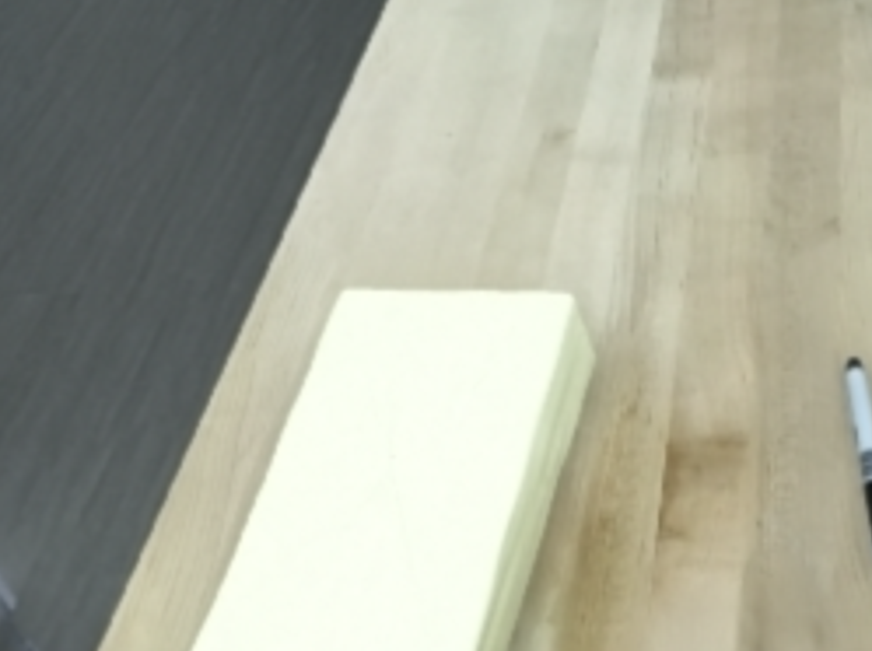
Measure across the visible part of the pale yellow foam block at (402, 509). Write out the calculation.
Actual span ≈ 13.9 cm
Edge pixels: (270, 469), (535, 550)
Span in pixels = √((535 − 270)² + (550 − 469)²) = 277 px
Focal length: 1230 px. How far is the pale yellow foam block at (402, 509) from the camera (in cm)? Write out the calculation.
Depth = focal length × actual span ÷ span in pixels = 1230 × 13.9 ÷ 277 = 61.7 cm
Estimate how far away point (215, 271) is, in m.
2.29
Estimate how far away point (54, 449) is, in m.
2.06
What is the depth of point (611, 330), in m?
0.70
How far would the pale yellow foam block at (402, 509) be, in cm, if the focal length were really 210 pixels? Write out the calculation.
Depth = focal length × actual span ÷ span in pixels = 210 × 13.9 ÷ 277 = 10.5 cm
